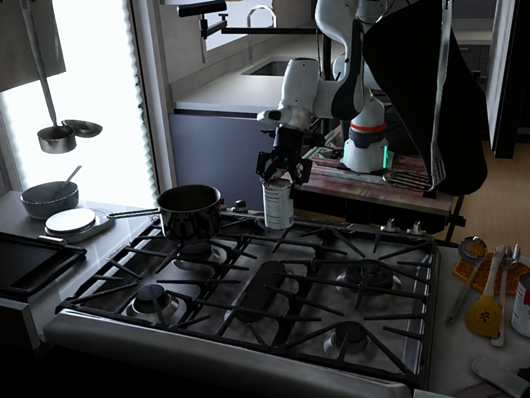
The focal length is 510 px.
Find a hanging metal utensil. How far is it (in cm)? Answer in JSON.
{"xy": [57, 136], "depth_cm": 106.7}
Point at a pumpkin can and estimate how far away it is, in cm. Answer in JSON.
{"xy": [282, 203], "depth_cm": 126.0}
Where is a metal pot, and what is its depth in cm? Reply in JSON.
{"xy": [191, 219], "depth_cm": 129.1}
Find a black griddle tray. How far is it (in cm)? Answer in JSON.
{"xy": [28, 257], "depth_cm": 136.3}
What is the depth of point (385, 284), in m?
1.210
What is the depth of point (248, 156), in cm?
274.5
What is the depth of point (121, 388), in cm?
105.8
